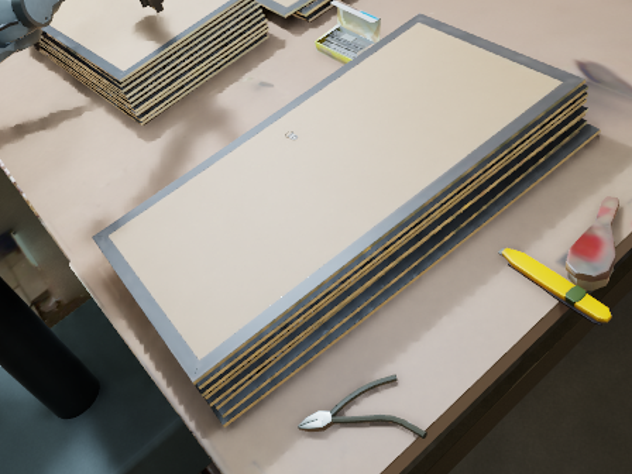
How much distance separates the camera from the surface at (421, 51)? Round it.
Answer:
97 cm.
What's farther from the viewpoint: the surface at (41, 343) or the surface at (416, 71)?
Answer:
The surface at (41, 343).
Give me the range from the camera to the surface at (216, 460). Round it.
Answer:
74 cm.
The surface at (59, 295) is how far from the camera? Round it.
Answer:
241 cm.
